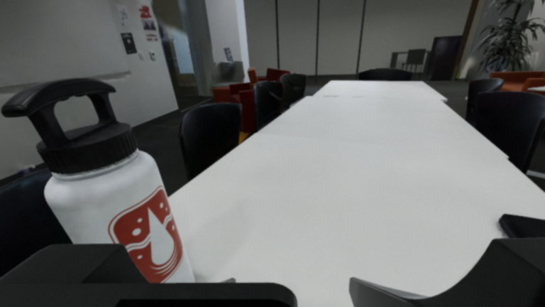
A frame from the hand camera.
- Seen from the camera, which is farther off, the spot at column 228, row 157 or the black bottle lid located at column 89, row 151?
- the spot at column 228, row 157
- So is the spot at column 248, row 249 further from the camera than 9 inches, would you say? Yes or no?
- yes
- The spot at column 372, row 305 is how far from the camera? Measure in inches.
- approximately 4.2 inches
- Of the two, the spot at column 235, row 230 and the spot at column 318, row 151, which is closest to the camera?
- the spot at column 235, row 230
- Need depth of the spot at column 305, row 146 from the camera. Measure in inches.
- approximately 28.5 inches
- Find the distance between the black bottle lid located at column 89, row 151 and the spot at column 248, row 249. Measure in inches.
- approximately 10.6 inches
